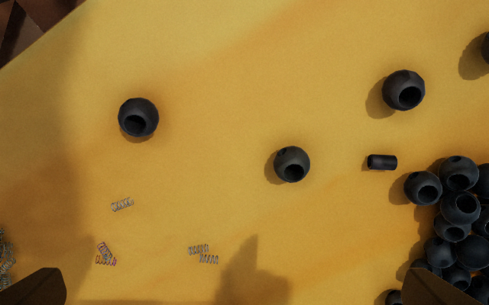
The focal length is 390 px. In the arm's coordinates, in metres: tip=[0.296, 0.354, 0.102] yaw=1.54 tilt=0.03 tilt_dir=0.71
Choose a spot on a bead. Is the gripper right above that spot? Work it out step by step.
Bead: at (453, 203)
Where the gripper would land: (234, 112)
Offset right in the picture ≈ 0.106 m
Offset up in the picture ≈ -0.041 m
Picture right, in the arm's axes = (cos(yaw), sin(yaw)) = (cos(1.54), sin(1.54)) = (0.031, 1.000)
Picture up, in the arm's axes = (-sin(yaw), cos(yaw)) = (-1.000, 0.031)
Move = offset right · picture right + offset up · picture up = 0.106 · (0.031, 1.000) + (-0.041) · (-1.000, 0.031) = (0.044, 0.105) m
New position = tip + move = (0.296, 0.354) + (0.044, 0.105) = (0.340, 0.459) m
Length of the move = √(0.044² + 0.105²) = 0.114 m
Lined up (within 0.02 m)? 0.114 ≥ 0.02, so no
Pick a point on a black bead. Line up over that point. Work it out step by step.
Black bead: at (147, 119)
Where the gripper would land: (234, 112)
Offset right in the picture ≈ -0.037 m
Offset up in the picture ≈ 0.004 m
Picture right, in the arm's axes = (cos(yaw), sin(yaw)) = (cos(1.54), sin(1.54)) = (0.031, 1.000)
Picture up, in the arm's axes = (-sin(yaw), cos(yaw)) = (-1.000, 0.031)
Move = offset right · picture right + offset up · picture up = -0.037 · (0.031, 1.000) + 0.004 · (-1.000, 0.031) = (-0.005, -0.037) m
New position = tip + move = (0.296, 0.354) + (-0.005, -0.037) = (0.291, 0.317) m
Length of the move = √((-0.005)² + (-0.037)²) = 0.037 m
Lined up before moving (within 0.02 m)? 0.037 ≥ 0.02, so no
